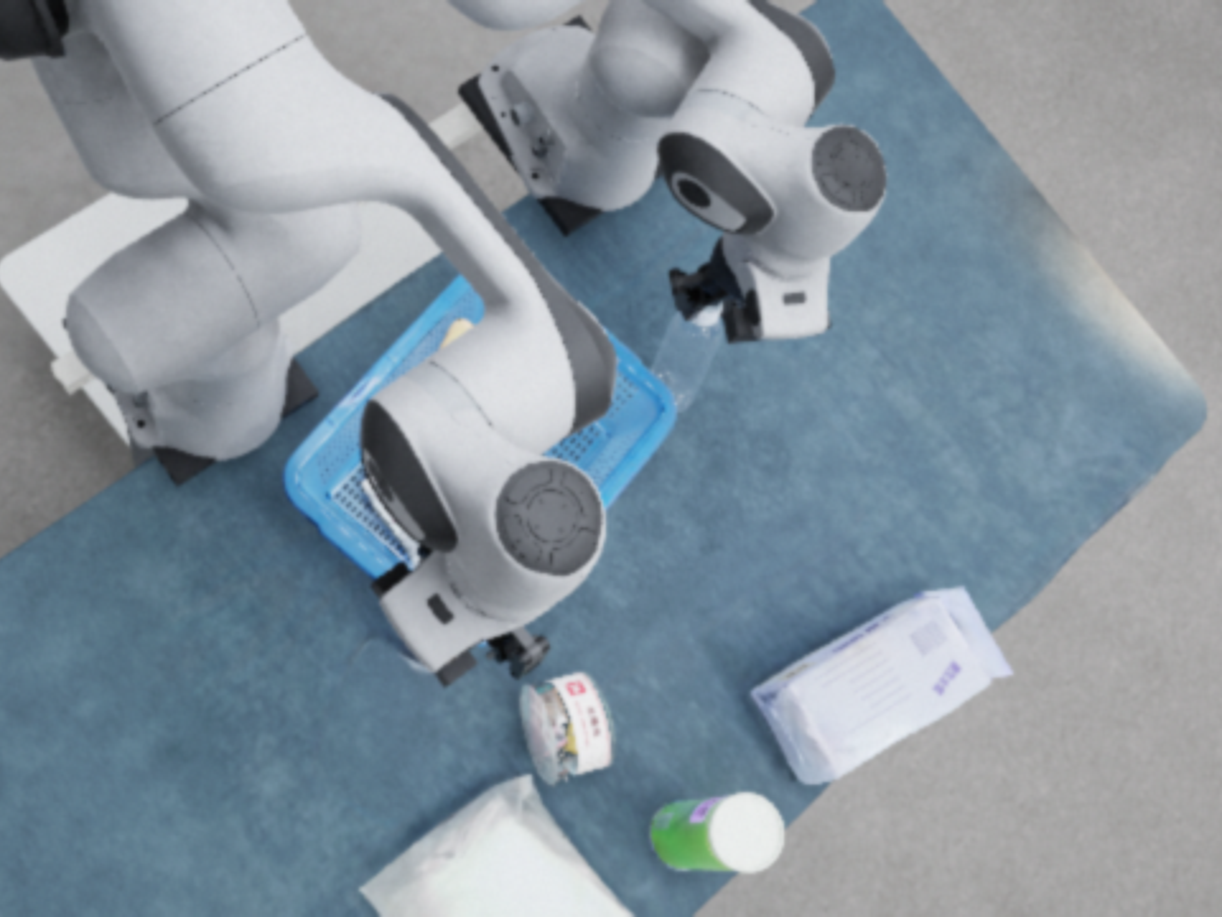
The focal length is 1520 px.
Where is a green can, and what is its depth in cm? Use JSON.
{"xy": [670, 839], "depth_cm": 146.9}
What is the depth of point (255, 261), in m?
1.185
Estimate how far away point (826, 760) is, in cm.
151.0
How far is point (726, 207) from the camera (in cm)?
122.5
